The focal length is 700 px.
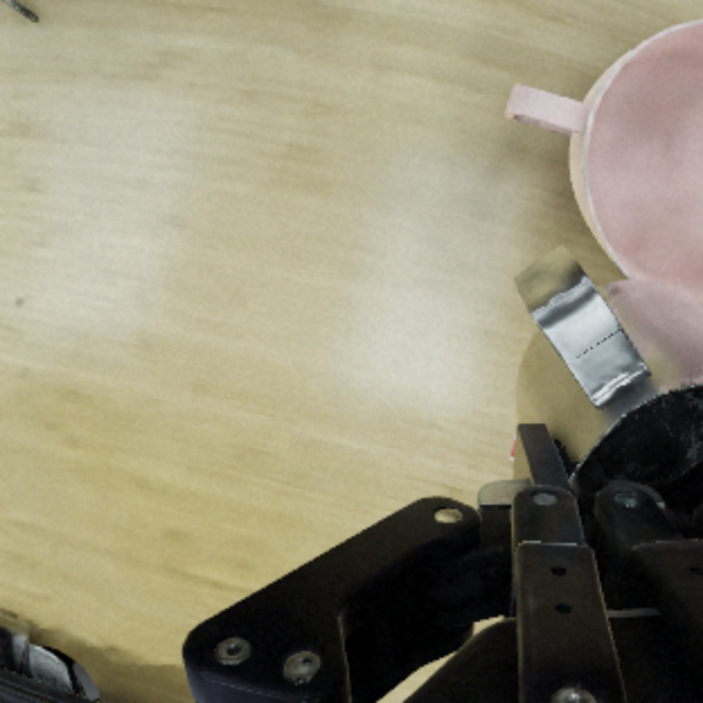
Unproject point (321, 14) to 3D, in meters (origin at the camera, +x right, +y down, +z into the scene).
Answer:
(-0.018, -0.171, 0.327)

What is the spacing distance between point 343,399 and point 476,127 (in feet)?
0.530

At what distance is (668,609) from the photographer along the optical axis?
0.278ft

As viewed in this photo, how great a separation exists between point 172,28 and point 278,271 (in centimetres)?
14.6

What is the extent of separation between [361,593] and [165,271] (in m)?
0.311

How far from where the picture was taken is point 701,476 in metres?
0.207

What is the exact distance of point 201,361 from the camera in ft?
1.281

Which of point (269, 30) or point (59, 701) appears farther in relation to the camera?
point (59, 701)

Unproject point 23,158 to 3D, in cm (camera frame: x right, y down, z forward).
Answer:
(-19.1, -11.8, 37.1)

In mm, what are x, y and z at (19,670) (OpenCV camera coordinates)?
(-282, 248, 489)

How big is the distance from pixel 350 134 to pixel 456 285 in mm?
94

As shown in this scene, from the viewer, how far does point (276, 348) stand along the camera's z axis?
38.1 cm

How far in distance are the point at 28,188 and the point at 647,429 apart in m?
0.352

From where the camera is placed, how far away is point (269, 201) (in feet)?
1.176

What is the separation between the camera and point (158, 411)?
404 mm

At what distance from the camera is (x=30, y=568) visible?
460 mm

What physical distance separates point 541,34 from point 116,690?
533mm

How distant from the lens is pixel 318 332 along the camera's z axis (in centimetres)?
37.5

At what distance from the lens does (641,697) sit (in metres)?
0.074
